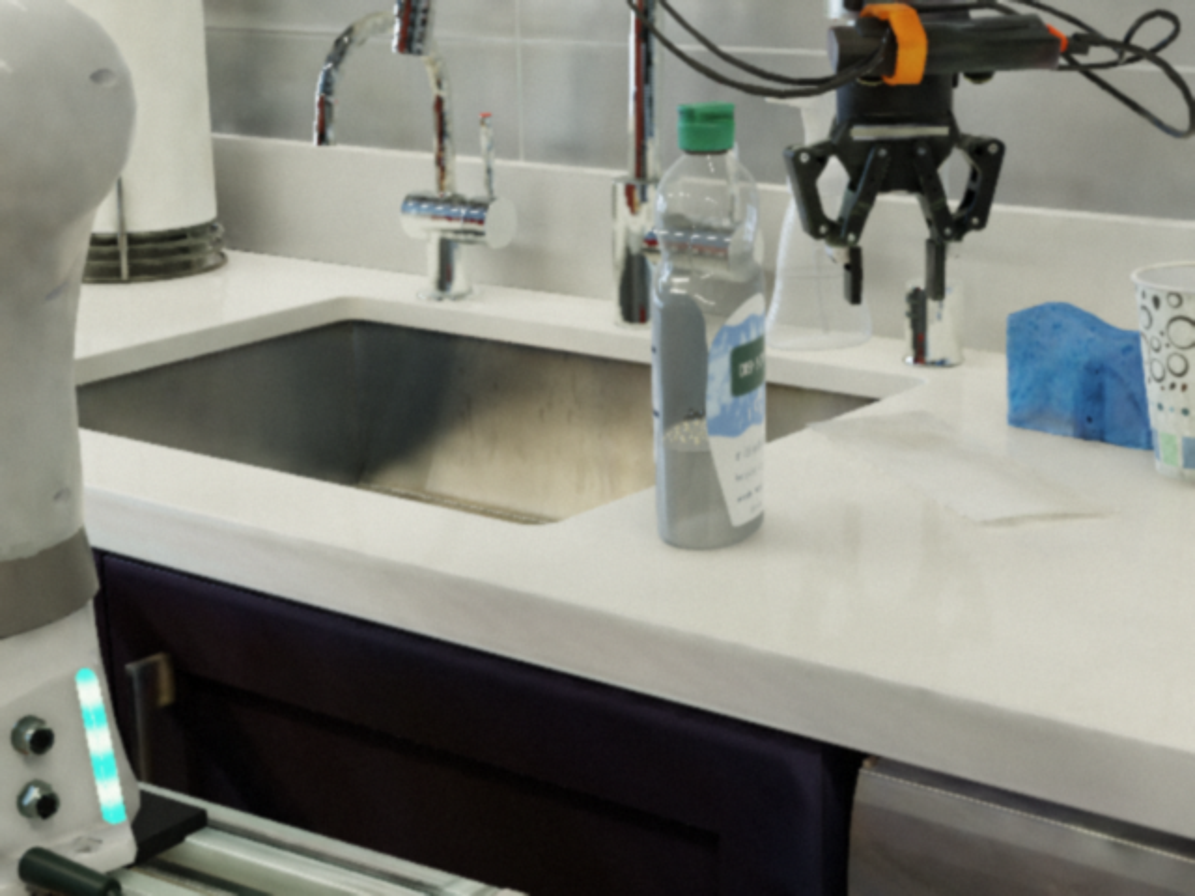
real length of the dish soap bottle located at [710, 366]:
0.7 feet.
the small chrome faucet gooseneck located at [327, 84] depth value:
5.6 feet.
the dish soap bottle located at [710, 366] - width:
0.2 feet.
the large chrome faucet spout located at [648, 62] camera distance:
5.5 feet.
